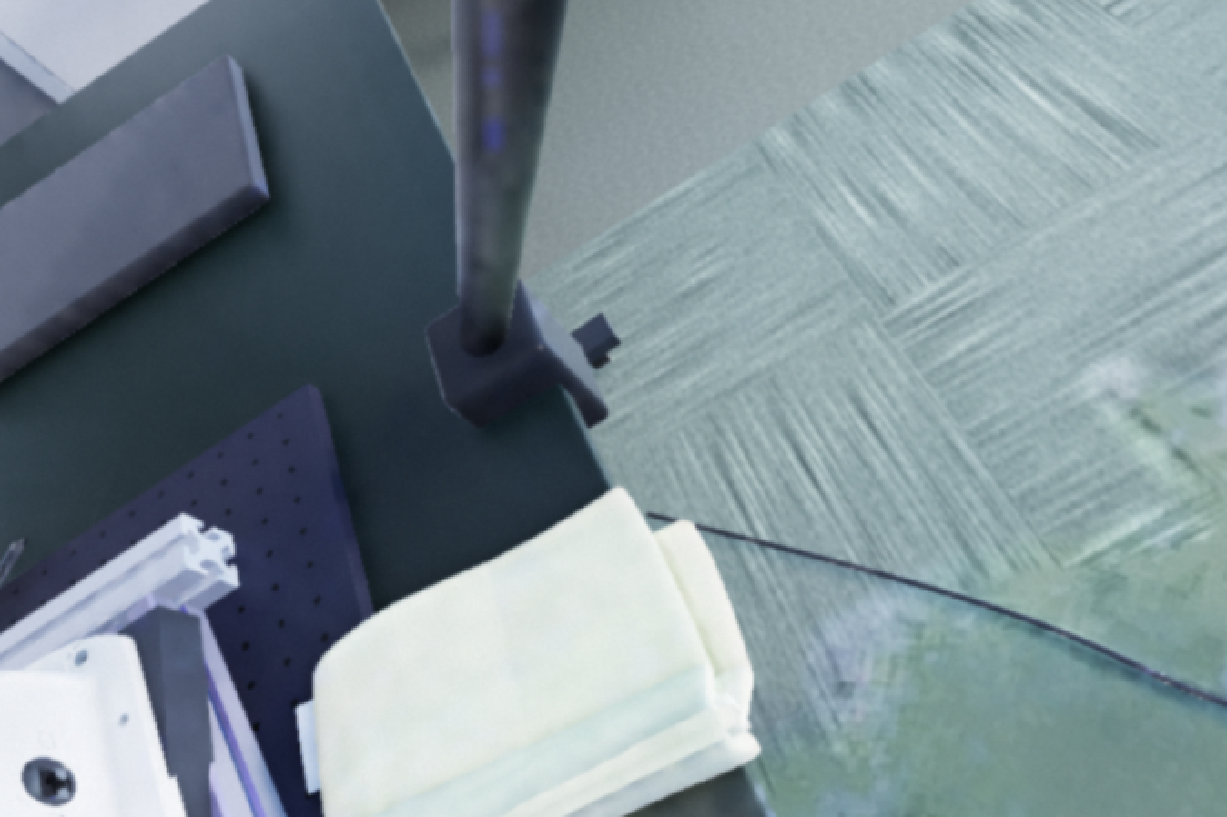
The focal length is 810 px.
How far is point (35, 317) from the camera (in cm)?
71.4
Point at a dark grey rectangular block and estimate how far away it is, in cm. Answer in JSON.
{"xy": [215, 182], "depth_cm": 71.2}
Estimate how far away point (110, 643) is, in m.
0.409
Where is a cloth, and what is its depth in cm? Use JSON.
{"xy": [465, 779], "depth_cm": 35.9}
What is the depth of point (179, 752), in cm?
37.6
